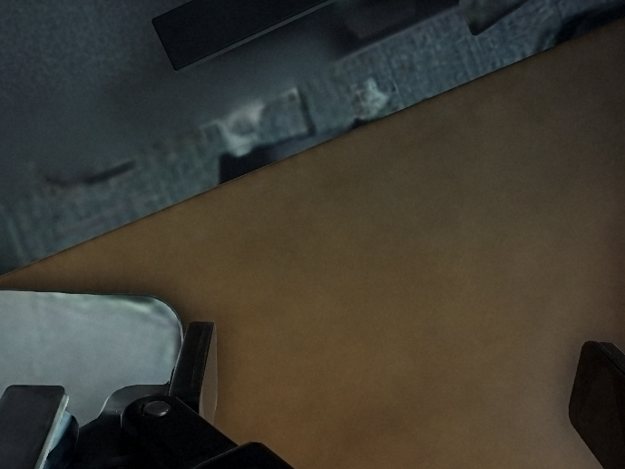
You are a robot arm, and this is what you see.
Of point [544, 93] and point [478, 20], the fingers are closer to point [544, 93].
